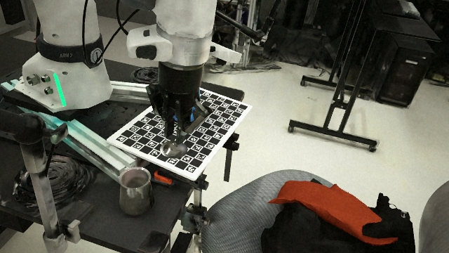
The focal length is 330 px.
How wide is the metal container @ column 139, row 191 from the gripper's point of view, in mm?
I'd estimate 56 mm.

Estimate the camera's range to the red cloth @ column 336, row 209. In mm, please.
744 mm, roughly.

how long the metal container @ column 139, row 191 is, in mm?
My estimate is 85 mm.

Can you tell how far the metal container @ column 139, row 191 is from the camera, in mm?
Roughly 557 mm.

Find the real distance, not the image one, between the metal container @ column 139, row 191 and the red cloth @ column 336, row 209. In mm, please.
449 mm or so.

